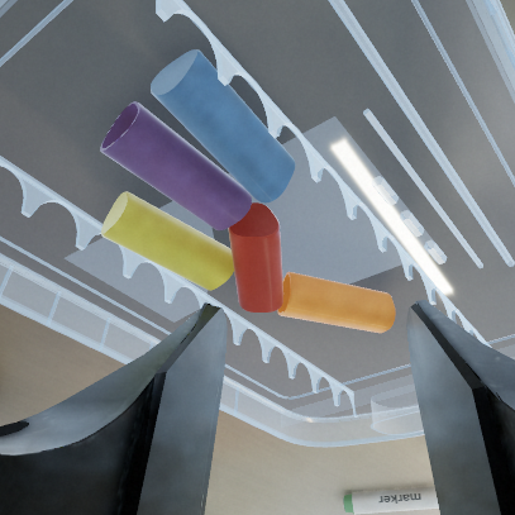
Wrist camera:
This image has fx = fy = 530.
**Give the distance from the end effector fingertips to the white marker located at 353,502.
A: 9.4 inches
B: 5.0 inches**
A

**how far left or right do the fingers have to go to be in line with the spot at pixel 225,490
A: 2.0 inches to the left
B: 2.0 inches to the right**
A

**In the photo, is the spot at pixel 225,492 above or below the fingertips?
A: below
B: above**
A

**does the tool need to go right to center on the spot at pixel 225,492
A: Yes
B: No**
B

